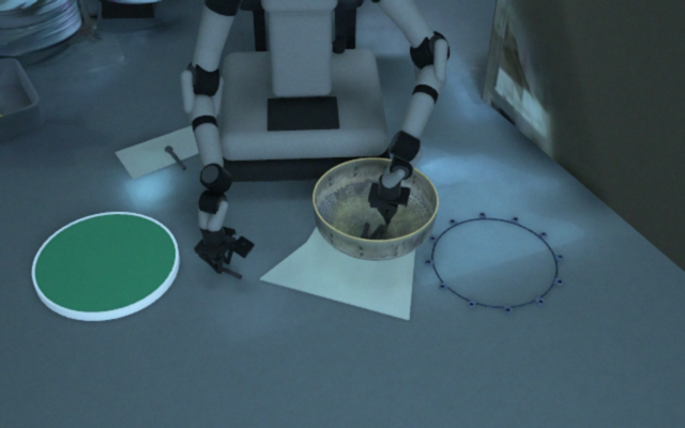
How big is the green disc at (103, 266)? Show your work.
True size ≈ 36.9 cm
Edge pixels: (34, 284), (177, 248)
Apparent size = √((177 − 34)² + (284 − 248)²) = 147 px
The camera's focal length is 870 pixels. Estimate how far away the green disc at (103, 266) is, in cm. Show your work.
Depth = focal length × true size / apparent size = 870 × 36.9 / 147 = 218.4 cm
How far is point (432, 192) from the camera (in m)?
2.322
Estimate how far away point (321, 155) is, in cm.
241.1
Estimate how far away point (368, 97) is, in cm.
250.8
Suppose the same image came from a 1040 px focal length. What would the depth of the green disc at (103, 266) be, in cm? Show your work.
Depth = focal length × true size / apparent size = 1040 × 36.9 / 147 = 261.1 cm
